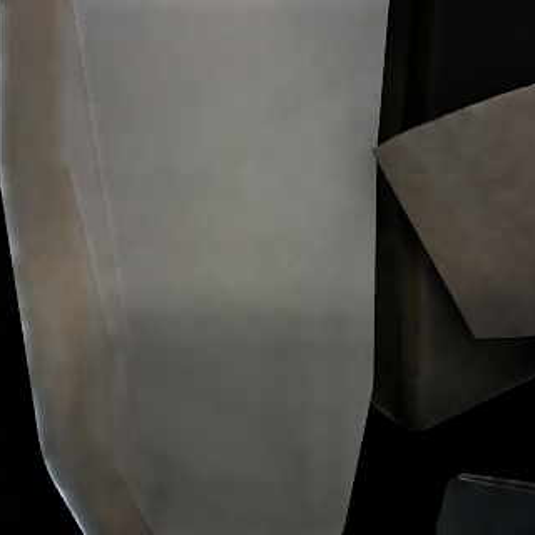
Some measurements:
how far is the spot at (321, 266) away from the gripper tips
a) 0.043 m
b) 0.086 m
a) 0.043 m

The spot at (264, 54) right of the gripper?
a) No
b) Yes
b) Yes

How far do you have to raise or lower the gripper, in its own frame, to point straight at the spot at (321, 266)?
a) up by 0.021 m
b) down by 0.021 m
a) up by 0.021 m

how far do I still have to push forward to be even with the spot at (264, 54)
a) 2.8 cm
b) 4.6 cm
b) 4.6 cm

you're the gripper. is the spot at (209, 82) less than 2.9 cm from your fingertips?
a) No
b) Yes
a) No

